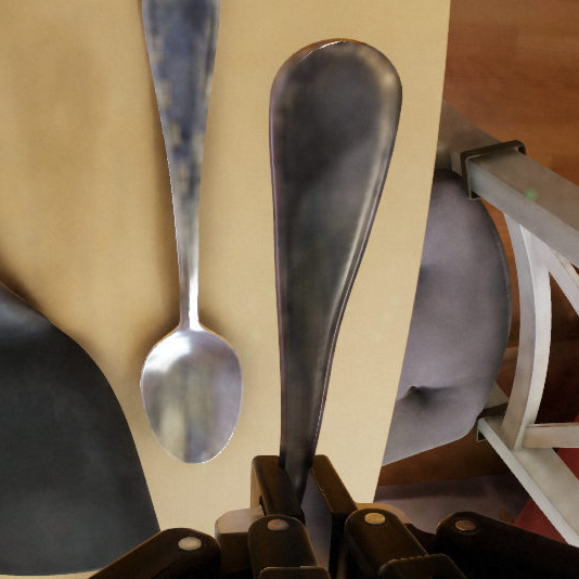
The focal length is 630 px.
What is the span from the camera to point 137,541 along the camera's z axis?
0.814ft

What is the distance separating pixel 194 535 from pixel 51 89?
0.141m

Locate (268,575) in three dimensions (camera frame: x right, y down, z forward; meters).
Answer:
(-0.003, 0.045, 0.093)

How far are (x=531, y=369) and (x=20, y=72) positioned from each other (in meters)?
0.555

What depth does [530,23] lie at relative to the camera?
0.938 meters

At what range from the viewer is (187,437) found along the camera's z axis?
25.5cm

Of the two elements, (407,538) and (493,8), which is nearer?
(407,538)

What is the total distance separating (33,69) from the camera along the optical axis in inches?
6.90

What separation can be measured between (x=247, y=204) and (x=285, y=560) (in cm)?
13.6

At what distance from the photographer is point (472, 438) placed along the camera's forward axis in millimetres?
1504

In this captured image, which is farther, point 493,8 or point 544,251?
point 493,8

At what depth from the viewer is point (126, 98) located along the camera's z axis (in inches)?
7.35

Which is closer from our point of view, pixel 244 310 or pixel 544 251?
pixel 244 310

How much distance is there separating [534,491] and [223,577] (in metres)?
0.614

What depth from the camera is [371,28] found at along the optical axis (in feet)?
0.616

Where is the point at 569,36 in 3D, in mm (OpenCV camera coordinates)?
(490, -437, 959)

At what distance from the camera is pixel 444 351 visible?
2.057 feet
